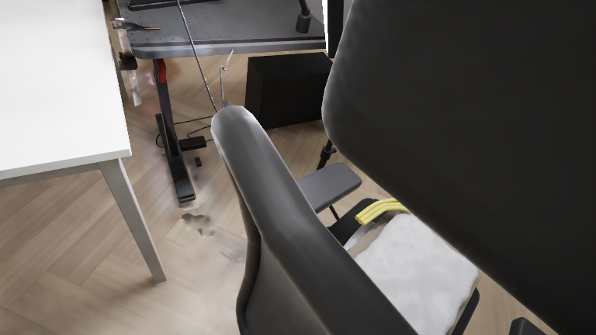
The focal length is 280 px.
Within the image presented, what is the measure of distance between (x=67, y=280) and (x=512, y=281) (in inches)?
53.77

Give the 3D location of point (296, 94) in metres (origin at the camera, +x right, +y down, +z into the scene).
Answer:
(-0.007, -0.410, 1.605)

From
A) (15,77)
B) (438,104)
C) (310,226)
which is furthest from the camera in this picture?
(15,77)

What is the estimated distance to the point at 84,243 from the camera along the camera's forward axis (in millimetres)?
1127

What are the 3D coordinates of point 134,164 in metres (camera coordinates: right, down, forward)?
(-0.811, -0.017, 1.412)

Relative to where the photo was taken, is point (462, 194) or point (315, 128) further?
point (315, 128)

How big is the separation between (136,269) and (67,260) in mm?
248

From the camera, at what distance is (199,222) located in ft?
4.211

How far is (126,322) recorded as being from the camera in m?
0.988

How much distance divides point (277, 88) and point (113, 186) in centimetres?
103.1

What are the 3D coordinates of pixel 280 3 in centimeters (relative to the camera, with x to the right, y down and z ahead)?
(-6.3, -59.1, 102.4)

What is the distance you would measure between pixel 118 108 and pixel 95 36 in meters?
0.328

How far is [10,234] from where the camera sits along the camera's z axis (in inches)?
42.95

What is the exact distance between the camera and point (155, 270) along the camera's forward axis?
0.994 meters

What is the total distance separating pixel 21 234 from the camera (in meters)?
1.099

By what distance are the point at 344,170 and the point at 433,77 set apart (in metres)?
0.706

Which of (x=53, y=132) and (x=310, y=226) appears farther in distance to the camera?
(x=53, y=132)

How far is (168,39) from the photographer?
2.373ft

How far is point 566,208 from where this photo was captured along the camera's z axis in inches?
2.05

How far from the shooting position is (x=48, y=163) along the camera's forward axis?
1.675 feet

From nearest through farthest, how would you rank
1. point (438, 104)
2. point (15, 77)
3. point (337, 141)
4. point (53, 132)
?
point (438, 104) → point (337, 141) → point (53, 132) → point (15, 77)

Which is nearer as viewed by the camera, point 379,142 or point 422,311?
point 379,142

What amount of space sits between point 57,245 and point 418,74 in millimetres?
1450
